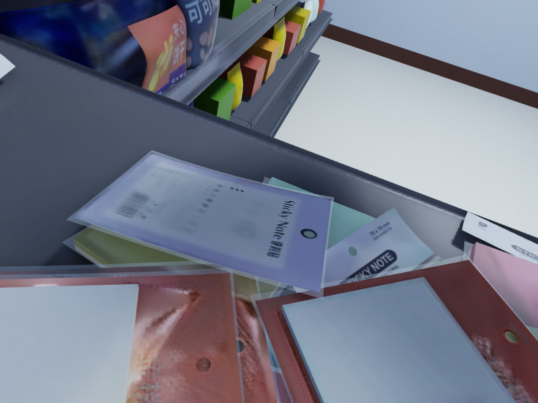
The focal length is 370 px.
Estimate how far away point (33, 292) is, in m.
0.16
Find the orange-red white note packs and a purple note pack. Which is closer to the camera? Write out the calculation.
Orange-red white note packs: pixel (60, 349), depth ≈ 14.1 cm
Purple note pack: pixel (171, 192), depth ≈ 21.9 cm
Depths: 14.1 < 21.9
Closer: orange-red white note packs
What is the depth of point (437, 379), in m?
0.15
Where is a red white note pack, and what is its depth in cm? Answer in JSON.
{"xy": [433, 351], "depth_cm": 15.9}
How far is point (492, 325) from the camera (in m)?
0.18
